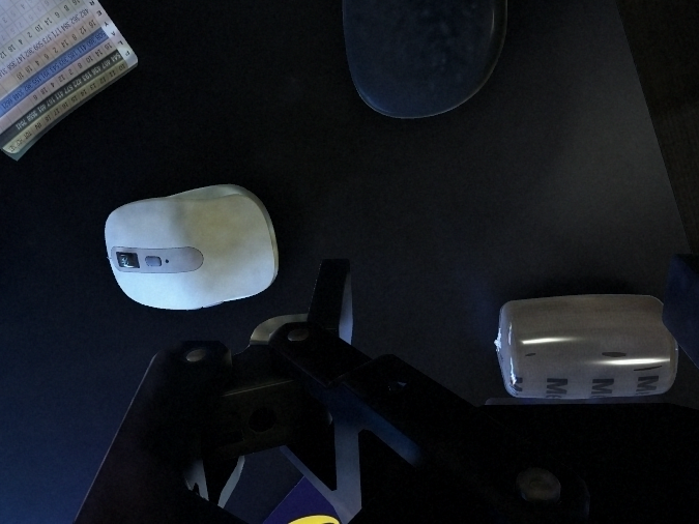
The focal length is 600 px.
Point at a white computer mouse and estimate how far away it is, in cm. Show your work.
Pixel: (226, 233)
Endpoints: (180, 192), (203, 307)
Span in pixels = √((203 - 180)² + (307 - 192)²) = 117 px
Real span ≈ 6.0 cm
Distance = focal length × real span / span in pixels = 600 × 6.0 / 117 = 30.8 cm
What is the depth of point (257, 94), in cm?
31.0
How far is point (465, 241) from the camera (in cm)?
32.0
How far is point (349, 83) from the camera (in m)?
0.305
